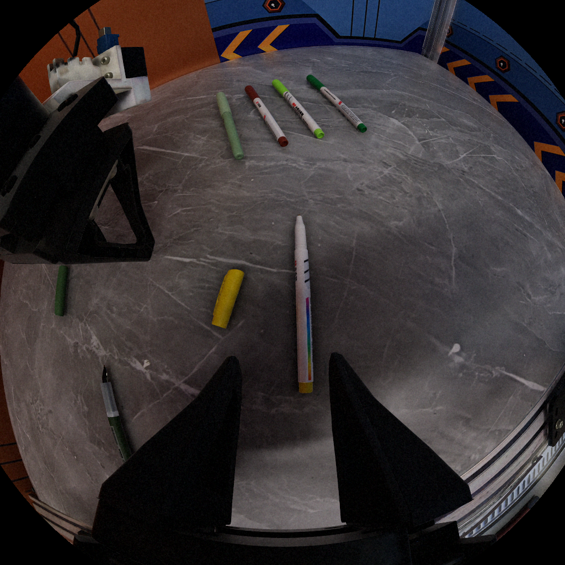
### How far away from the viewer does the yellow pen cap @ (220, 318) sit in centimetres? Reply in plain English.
I'd estimate 15.2 cm.

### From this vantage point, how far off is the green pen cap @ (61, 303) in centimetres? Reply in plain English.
17.0 cm.

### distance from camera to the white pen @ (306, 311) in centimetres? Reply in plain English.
The white pen @ (306, 311) sits about 15.1 cm away.

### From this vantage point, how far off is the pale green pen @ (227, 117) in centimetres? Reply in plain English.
It's about 21.0 cm away.

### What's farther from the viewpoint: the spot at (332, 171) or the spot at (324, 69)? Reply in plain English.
The spot at (324, 69) is further.

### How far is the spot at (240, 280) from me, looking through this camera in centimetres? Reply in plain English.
Roughly 16.2 cm.

